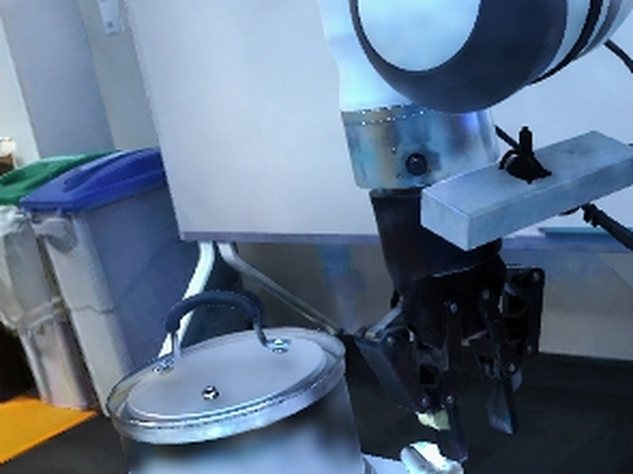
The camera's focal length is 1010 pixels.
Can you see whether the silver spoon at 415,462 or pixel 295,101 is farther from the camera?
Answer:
Pixel 295,101.
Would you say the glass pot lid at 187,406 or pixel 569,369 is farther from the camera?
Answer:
Pixel 569,369.
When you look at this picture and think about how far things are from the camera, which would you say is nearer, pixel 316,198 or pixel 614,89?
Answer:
Pixel 614,89.
